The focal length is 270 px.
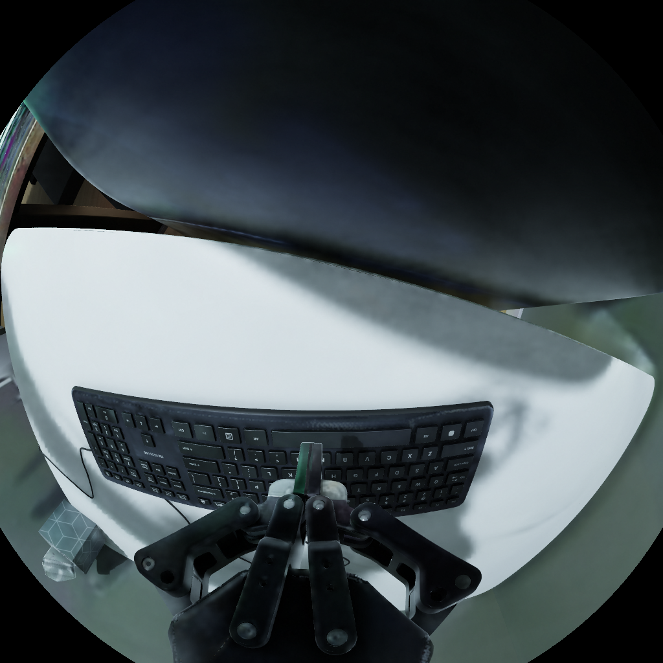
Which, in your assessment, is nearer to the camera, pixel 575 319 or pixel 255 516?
pixel 255 516

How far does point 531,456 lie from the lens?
0.792ft

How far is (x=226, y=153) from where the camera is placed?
8.2 centimetres

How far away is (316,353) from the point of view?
0.198m

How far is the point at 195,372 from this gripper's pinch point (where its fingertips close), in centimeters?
12.8

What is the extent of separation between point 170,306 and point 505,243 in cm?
23.1

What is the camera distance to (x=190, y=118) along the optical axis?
60mm

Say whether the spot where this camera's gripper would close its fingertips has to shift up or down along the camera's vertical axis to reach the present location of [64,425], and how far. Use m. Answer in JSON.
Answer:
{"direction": "down", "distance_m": 0.071}

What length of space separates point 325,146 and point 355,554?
44.5 cm

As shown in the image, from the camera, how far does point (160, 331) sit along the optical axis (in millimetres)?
193

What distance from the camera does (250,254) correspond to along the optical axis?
17.7 cm

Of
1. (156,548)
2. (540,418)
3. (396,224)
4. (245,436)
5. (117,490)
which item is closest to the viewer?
(156,548)

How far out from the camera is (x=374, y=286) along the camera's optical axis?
184mm

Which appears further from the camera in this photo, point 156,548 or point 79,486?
point 79,486

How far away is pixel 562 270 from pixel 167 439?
1.107 feet

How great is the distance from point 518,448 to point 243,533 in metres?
0.301

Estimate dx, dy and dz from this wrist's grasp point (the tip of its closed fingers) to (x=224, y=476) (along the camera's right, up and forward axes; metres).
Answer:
(-0.091, -0.069, 0.075)

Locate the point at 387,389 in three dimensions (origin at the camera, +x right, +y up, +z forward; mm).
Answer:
(45, -47, 208)

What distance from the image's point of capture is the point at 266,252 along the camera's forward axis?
0.580 feet

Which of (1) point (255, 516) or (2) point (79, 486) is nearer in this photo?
(1) point (255, 516)

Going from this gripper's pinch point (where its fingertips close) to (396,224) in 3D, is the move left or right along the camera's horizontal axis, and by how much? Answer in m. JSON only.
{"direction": "right", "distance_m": 0.043}

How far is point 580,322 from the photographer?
0.536 metres

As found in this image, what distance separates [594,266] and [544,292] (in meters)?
0.078

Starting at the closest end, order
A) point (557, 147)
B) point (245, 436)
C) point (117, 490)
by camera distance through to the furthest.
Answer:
1. point (557, 147)
2. point (245, 436)
3. point (117, 490)

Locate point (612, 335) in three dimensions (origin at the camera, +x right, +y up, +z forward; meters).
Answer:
(0.732, -0.011, 0.412)

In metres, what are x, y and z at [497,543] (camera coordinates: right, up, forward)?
(0.311, -0.397, 0.313)

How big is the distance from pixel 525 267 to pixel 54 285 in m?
0.426
